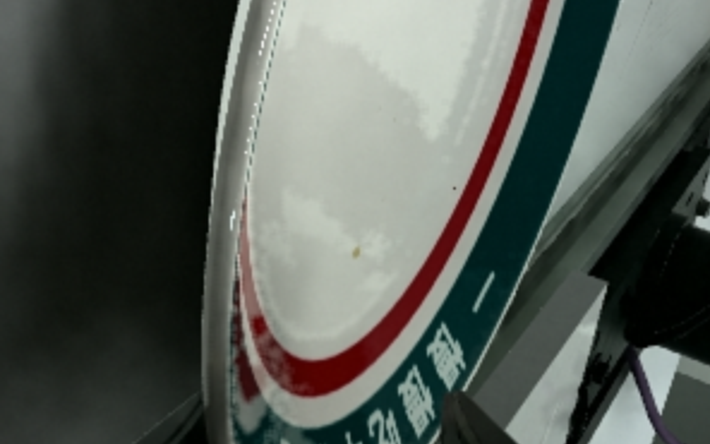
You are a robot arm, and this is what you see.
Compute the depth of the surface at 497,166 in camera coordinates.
26.4 centimeters
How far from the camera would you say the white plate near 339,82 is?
16.7 centimeters
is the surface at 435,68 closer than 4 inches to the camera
no
